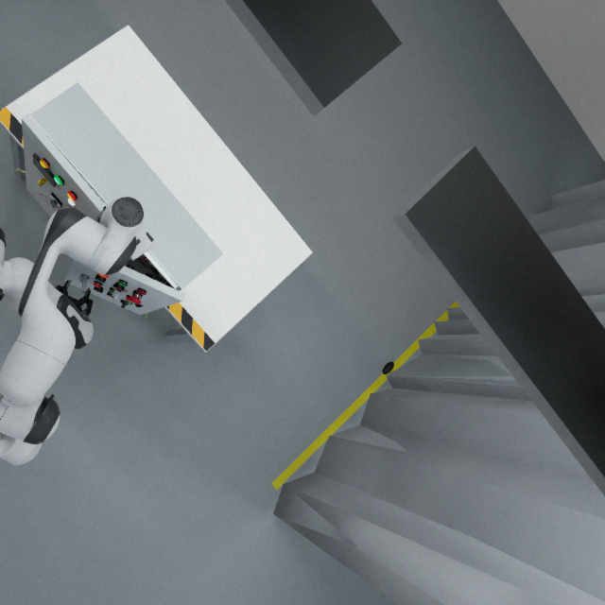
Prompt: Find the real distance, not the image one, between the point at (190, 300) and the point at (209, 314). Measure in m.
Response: Best guess: 0.10 metres.

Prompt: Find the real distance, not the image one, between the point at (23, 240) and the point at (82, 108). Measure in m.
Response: Best guess: 1.66 metres.

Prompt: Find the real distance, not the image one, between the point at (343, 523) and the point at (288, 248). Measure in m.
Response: Best guess: 1.24 metres.

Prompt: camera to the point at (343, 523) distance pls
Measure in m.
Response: Around 2.82 metres.

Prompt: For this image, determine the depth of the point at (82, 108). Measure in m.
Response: 1.71 metres, roughly.

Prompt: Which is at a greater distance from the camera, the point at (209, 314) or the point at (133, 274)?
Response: The point at (209, 314) is farther.

